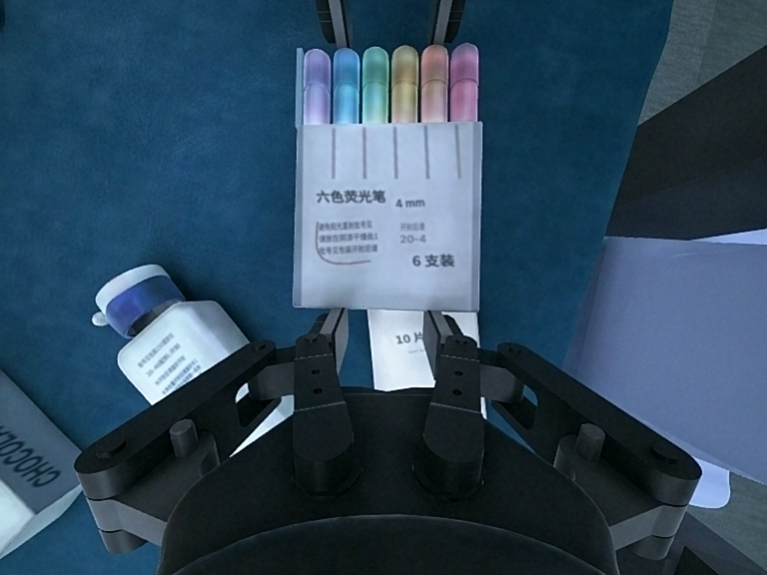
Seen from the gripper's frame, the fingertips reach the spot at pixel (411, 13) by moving 2.1 cm to the right, 20.1 cm up and 14.4 cm forward.
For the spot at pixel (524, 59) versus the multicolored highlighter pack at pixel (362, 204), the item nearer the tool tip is the multicolored highlighter pack.
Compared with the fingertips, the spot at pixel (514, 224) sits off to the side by 10.2 cm to the right.
